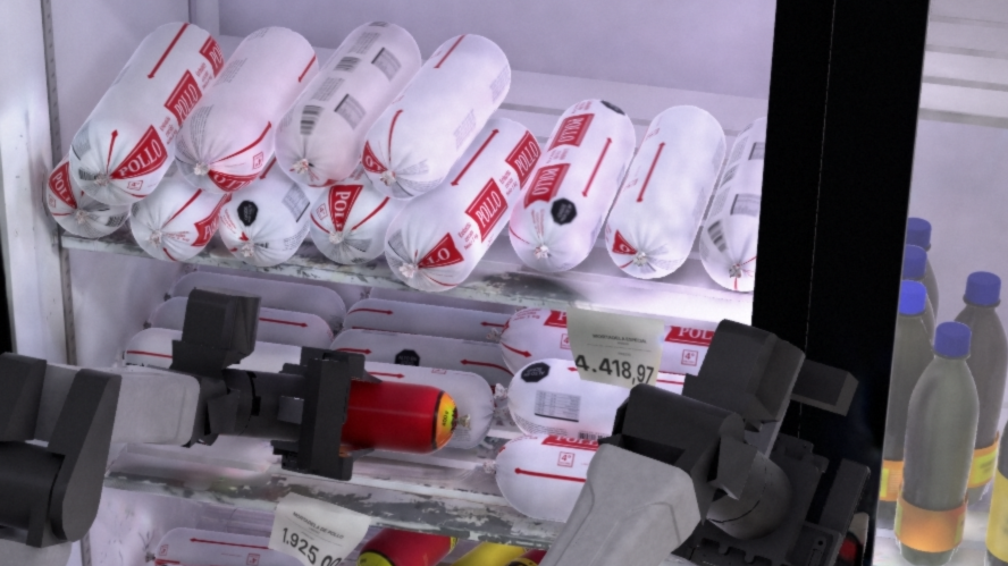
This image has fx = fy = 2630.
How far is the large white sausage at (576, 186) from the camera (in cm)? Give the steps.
Real span ≈ 7.3 cm
Edges: (534, 166), (611, 204)
Apparent span = √((611 - 534)² + (204 - 166)²) = 86 px
Distance from the camera = focal length · real span / apparent span = 2630 · 7.3 / 86 = 223.2 cm
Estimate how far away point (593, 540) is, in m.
1.578
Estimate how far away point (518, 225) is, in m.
2.185
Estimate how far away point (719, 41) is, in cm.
256.7
